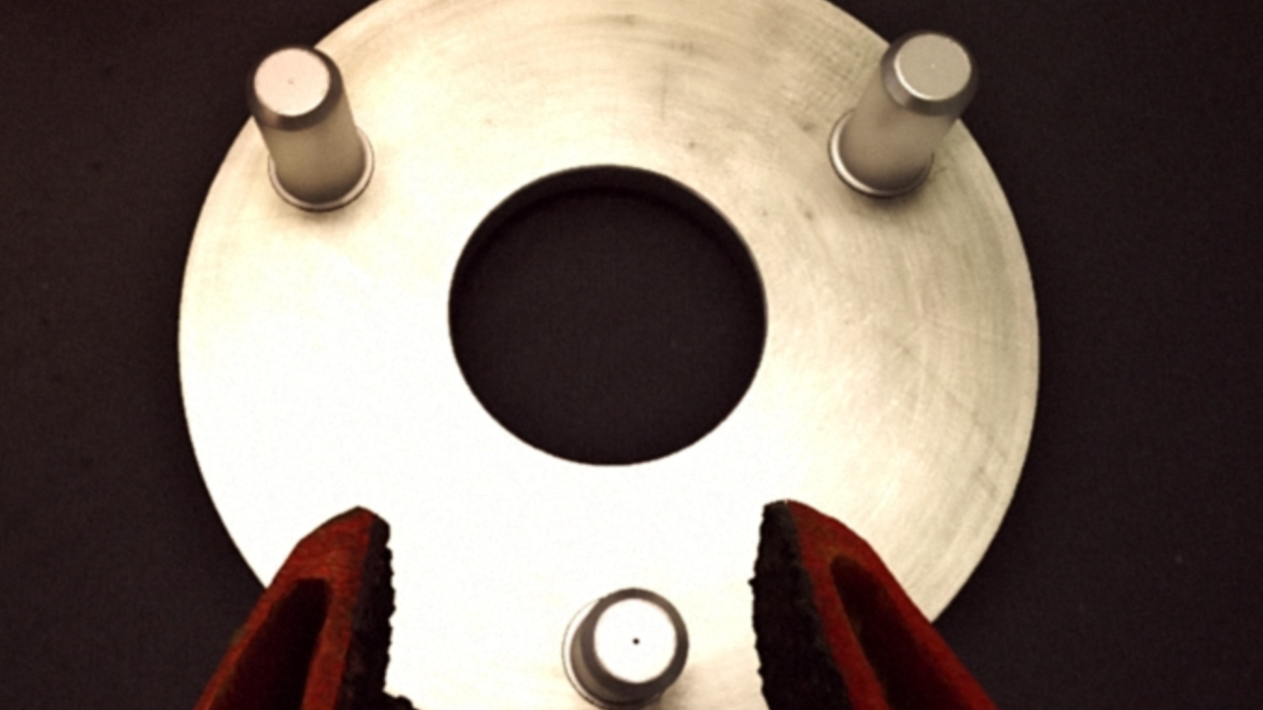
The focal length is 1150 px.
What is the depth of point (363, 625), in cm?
8.8
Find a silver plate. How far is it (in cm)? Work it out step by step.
Pixel: (296, 253)
Edge pixels: (179, 348), (1039, 348)
Size in pixels = 1039 − 179 = 860 px
Real size ≈ 13.6 cm
Depth = focal length × real size / size in pixels = 1150 × 13.6 / 860 = 18.2 cm
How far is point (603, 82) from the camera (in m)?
0.19
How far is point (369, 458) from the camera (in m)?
0.18
